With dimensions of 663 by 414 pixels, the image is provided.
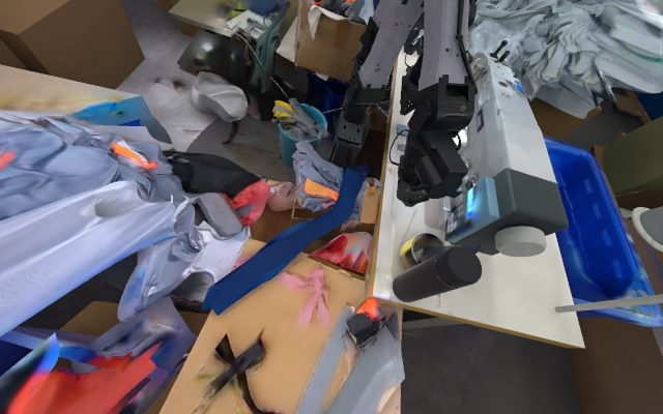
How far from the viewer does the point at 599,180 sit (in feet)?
3.778

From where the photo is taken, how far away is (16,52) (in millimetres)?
1125

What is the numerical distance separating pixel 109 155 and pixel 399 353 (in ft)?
2.389

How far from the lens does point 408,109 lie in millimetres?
748

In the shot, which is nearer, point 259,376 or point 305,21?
point 259,376

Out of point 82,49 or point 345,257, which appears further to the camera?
point 82,49

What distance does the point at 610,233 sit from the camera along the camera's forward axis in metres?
1.044

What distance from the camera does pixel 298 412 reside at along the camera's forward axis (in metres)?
0.443

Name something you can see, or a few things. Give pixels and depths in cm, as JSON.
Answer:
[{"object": "red crumpled fabric", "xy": [346, 253], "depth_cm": 64.5}, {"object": "grey cloth", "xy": [377, 370], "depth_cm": 48.6}, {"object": "cardboard sheets", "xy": [293, 319], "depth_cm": 52.1}, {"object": "blue fabric strip", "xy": [311, 234], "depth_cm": 60.3}]

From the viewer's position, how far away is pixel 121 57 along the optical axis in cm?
155.0

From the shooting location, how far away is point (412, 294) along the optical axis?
50.5 cm

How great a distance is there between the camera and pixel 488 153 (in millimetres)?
548

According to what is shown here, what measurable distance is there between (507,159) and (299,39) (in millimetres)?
1030

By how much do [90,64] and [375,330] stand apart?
1.916m

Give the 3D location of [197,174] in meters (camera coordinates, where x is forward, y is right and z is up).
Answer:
(0.736, -0.385, 0.094)

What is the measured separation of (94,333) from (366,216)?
33.49 inches

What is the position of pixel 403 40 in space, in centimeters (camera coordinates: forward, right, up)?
(51.8, 14.6, 33.6)
